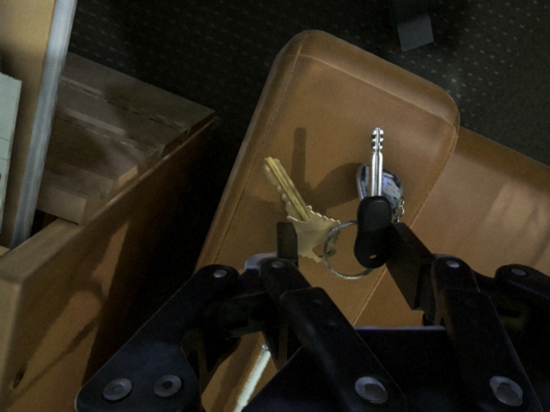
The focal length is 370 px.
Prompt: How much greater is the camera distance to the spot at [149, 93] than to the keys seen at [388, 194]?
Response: ~48.1 centimeters

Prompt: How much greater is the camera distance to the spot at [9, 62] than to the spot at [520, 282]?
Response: ~7.0 centimeters

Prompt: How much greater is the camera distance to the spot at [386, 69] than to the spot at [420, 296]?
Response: ~6.3 centimeters

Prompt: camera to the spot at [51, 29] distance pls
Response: ~17.6 centimeters

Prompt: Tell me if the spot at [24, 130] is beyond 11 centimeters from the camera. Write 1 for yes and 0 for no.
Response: 1

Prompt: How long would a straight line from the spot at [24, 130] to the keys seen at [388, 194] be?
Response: ~18.8 centimeters

